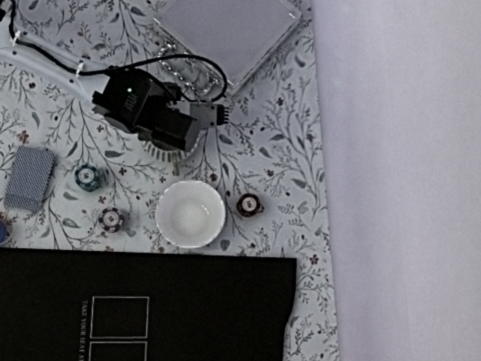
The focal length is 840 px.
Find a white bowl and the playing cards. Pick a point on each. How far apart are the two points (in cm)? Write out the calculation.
White bowl: pixel (192, 226), depth ≈ 152.6 cm
Playing cards: pixel (26, 174), depth ≈ 149.2 cm
Gap in the image plane ≈ 30.6 cm
Depth gap = 152.6 - 149.2 = 3.4 cm
Total distance = sqrt(gap in the image plane^2 + depth gap^2) = sqrt(30.6^2 + 3.4^2) = 30.8 cm
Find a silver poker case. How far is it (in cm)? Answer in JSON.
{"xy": [230, 30], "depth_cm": 155.8}
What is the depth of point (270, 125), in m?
1.59
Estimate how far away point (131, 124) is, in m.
1.26
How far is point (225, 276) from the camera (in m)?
1.52
